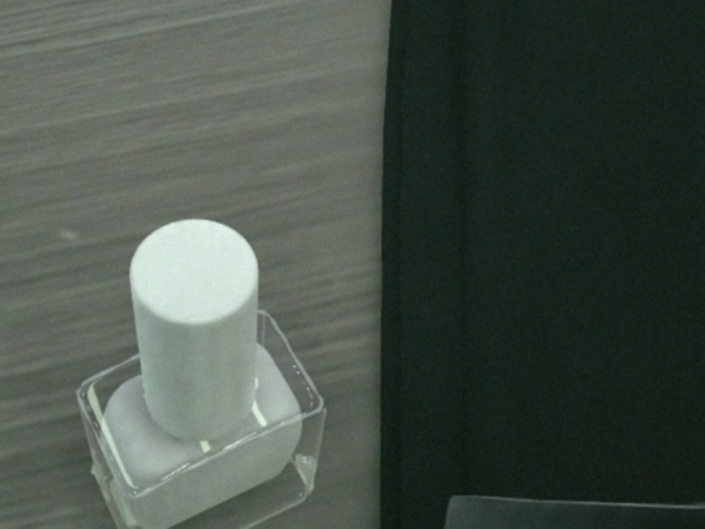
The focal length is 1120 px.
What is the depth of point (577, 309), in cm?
19.9
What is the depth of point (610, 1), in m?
0.256
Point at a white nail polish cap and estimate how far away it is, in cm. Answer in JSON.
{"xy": [182, 288], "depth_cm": 13.4}
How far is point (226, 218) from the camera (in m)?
0.221
